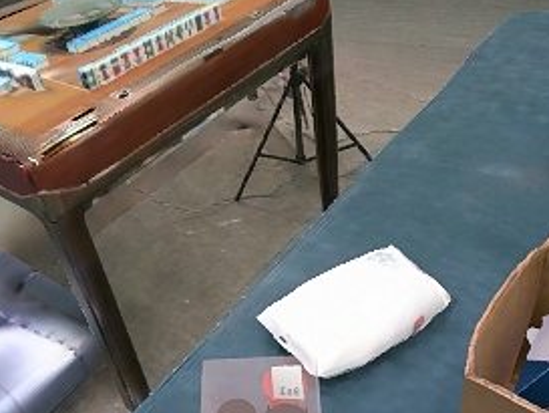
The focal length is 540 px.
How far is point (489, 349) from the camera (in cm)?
34.6
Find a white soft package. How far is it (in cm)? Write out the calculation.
Location: (334, 315)
Edge pixels: (289, 351), (422, 271)
Size in pixels = sqrt((422 - 289)^2 + (351 - 271)^2) = 155 px
True size: about 15.5 cm
Depth = focal length * true size / size in pixels = 540 * 15.5 / 155 = 54.0 cm
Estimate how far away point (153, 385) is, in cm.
143.0
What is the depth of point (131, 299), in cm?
170.3
